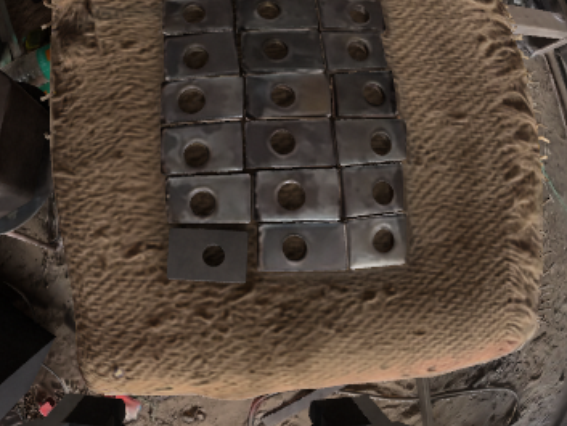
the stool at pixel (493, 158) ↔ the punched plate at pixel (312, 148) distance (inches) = 4
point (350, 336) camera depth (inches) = 7
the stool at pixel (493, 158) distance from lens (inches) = 7
